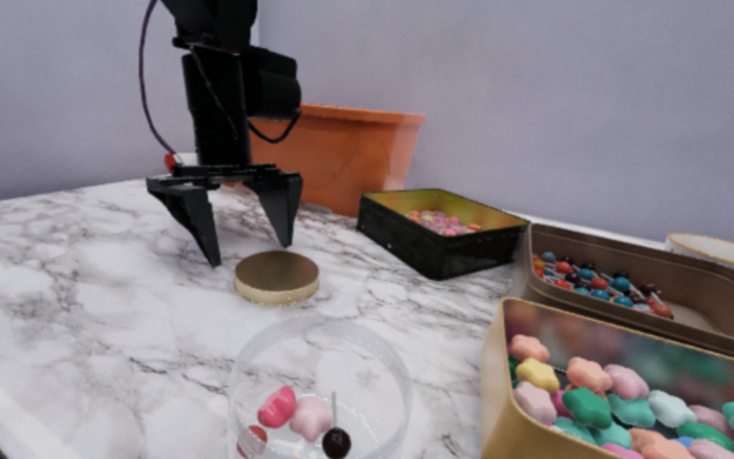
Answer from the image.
further back: the puffy star at (544,381) or the gold round lid at (263,279): the gold round lid
the puffy star at (544,381) to the gold round lid at (263,279) straight line: 22.3 centimetres
point (550,343) to point (628,389) depth separation: 3.7 centimetres
range point (525,393) to point (566,407): 3.0 centimetres
deeper object, point (338,443) vs point (525,393): point (525,393)
point (219,357) camera depth: 20.7 centimetres
point (550,343) to point (444,320) dist: 7.9 centimetres
